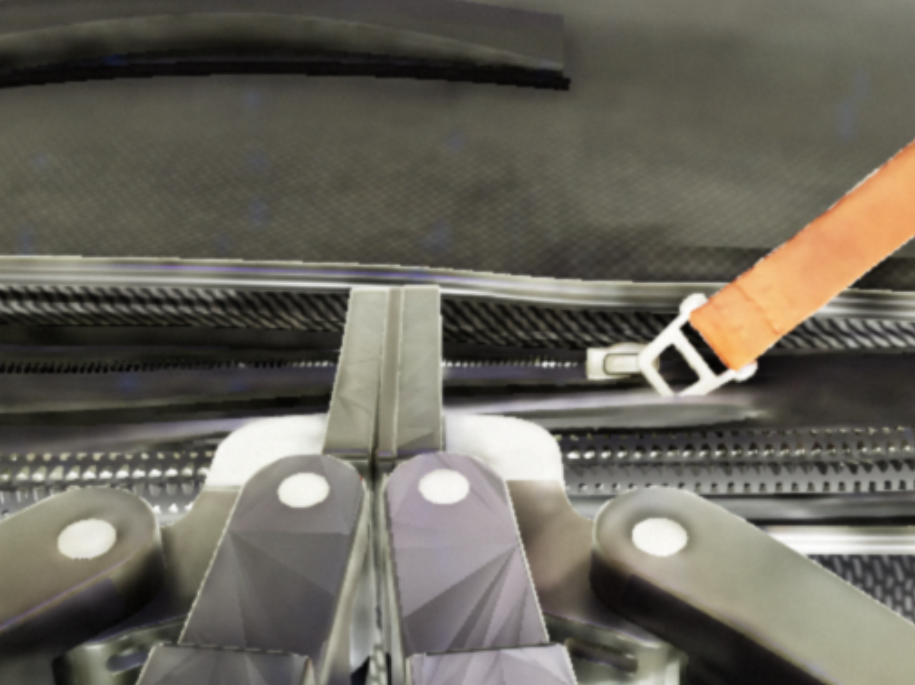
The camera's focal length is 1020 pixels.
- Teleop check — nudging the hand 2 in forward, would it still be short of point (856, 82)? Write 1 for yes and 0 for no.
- 1
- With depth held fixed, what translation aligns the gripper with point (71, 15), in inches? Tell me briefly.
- 2.7 in to the left and 0.8 in up, roughly.
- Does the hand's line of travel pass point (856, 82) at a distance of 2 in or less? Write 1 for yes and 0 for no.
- 0
